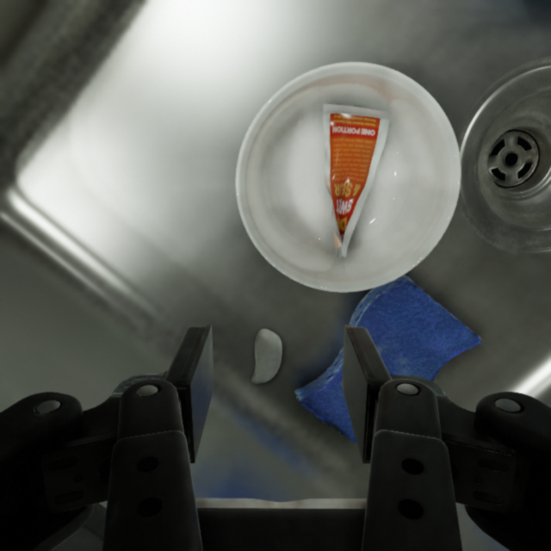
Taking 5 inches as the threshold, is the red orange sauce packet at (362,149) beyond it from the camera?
yes
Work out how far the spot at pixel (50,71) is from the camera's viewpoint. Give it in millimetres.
265 millimetres
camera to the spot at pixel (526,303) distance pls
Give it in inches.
12.3 inches
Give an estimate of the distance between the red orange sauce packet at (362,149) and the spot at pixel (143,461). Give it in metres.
0.237 metres
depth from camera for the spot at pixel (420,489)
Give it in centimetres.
6.4 centimetres
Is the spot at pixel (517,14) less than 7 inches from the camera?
no
